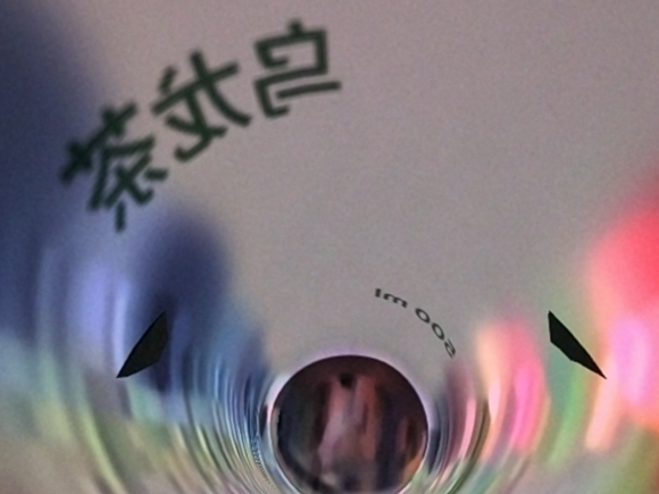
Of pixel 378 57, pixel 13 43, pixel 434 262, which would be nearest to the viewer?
pixel 13 43

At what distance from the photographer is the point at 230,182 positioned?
0.227 ft

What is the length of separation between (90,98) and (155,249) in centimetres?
2.3

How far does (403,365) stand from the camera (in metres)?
0.17

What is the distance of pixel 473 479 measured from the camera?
0.07m

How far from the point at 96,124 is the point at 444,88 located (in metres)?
0.04

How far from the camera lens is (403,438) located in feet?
0.53

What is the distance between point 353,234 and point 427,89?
0.04 meters

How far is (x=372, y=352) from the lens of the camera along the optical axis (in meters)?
0.17

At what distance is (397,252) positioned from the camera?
9.6cm

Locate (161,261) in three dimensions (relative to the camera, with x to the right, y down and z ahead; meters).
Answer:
(-0.025, 0.002, 0.063)

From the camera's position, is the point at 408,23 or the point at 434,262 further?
the point at 434,262

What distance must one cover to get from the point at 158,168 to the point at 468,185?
49 millimetres

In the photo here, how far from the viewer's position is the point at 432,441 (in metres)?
0.15

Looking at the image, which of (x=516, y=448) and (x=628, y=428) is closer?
(x=628, y=428)

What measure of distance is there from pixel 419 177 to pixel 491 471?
0.05 metres

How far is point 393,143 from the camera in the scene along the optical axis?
0.07m

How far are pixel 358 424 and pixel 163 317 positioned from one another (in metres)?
0.12

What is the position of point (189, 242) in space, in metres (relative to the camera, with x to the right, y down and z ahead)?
(-0.023, -0.001, 0.068)

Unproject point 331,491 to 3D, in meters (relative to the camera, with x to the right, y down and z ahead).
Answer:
(0.001, 0.093, 0.152)

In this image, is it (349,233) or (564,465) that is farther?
(349,233)

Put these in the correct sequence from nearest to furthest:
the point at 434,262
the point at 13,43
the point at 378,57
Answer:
the point at 13,43 < the point at 378,57 < the point at 434,262

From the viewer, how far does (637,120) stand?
4.5 cm
